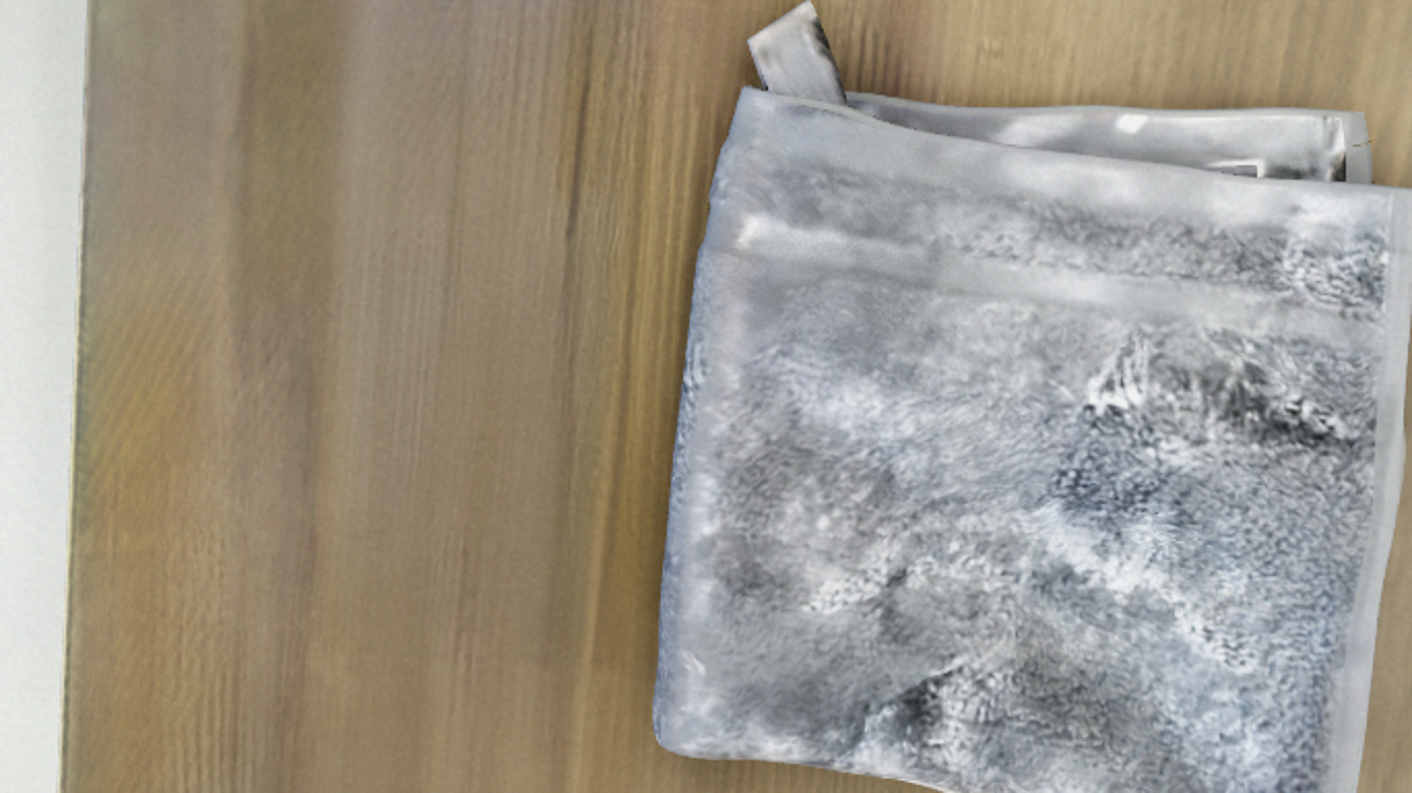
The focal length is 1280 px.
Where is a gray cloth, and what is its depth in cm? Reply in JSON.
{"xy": [1177, 381], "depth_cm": 30.6}
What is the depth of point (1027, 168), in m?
0.310
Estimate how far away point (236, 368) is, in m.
0.372
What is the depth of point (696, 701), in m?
0.328
